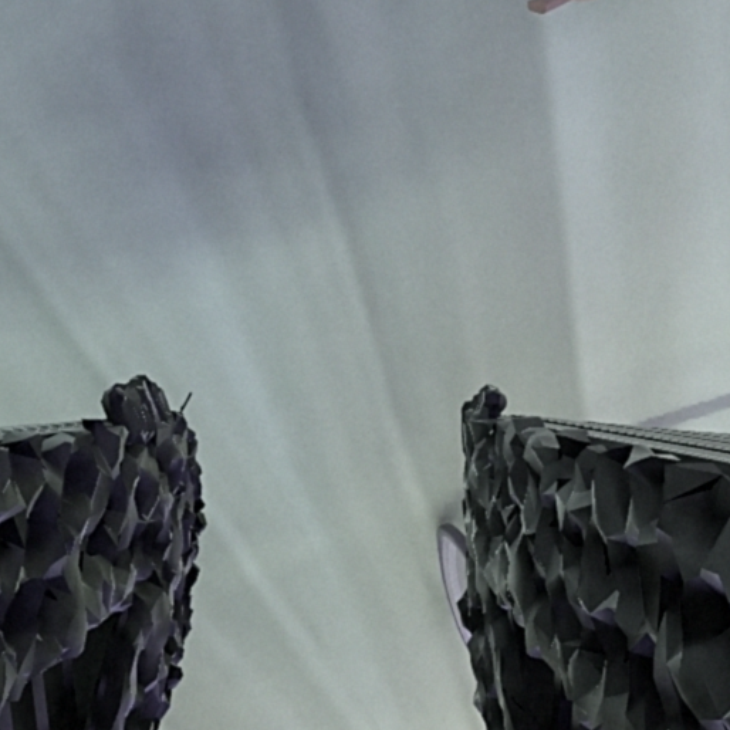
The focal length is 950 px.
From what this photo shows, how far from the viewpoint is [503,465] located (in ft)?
0.21

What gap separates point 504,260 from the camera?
0.567ft

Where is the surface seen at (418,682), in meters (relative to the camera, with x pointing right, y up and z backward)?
(0.014, -0.084, -0.256)

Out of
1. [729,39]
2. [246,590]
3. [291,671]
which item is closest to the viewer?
[729,39]

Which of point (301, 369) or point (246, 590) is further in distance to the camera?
point (246, 590)

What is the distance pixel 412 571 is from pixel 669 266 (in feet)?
0.30

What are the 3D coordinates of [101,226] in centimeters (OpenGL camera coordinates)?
(-4.1, 2.2, -14.7)

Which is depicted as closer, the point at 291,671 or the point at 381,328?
the point at 381,328

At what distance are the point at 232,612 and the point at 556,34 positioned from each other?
142mm

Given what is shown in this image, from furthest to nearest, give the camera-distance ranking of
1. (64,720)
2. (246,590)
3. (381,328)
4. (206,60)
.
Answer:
(246,590) > (381,328) > (206,60) > (64,720)

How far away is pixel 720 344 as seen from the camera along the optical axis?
0.665 ft

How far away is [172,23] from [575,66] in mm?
65

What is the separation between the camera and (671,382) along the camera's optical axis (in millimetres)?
206

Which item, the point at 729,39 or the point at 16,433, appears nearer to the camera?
the point at 16,433

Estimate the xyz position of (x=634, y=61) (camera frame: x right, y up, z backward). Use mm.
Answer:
(44, 50, -153)

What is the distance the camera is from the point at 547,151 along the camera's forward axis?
160mm

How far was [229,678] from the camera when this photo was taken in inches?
9.13

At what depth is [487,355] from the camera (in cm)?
18.7

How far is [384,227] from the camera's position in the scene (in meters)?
0.16

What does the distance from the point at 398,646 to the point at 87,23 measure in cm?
17.1

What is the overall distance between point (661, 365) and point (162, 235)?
0.11 metres

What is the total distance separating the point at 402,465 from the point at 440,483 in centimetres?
1.2

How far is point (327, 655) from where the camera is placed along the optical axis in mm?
237
